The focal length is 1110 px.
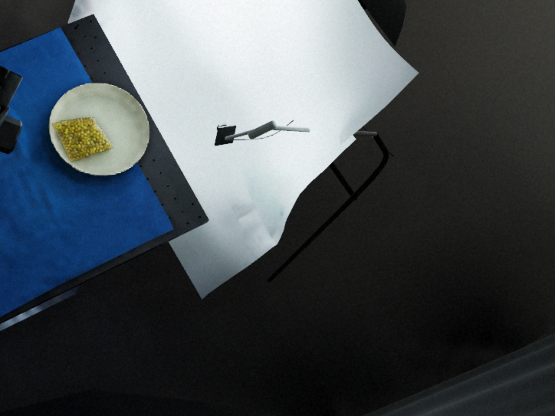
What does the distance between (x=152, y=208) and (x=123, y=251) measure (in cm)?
10.7

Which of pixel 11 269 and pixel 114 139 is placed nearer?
pixel 11 269

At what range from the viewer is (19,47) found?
222.6 centimetres

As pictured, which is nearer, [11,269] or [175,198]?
[11,269]

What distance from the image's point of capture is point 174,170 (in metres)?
2.234

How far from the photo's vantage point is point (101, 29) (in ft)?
7.515

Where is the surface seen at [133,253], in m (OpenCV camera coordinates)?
(-0.281, 0.088, 2.156)

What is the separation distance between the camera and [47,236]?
6.932 ft

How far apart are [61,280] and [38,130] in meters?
0.307

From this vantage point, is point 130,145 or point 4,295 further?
point 130,145

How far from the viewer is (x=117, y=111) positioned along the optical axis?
7.336 ft

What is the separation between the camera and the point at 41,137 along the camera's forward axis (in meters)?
2.176

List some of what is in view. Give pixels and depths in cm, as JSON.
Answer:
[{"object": "white plate", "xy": [96, 101], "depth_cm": 223.0}]

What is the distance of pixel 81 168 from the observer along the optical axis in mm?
2171

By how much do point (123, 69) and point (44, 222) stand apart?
1.217 ft

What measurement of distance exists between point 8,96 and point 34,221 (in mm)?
403

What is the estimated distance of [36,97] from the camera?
2202 millimetres

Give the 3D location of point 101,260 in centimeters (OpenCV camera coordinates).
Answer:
(-33.8, 10.1, 213.0)
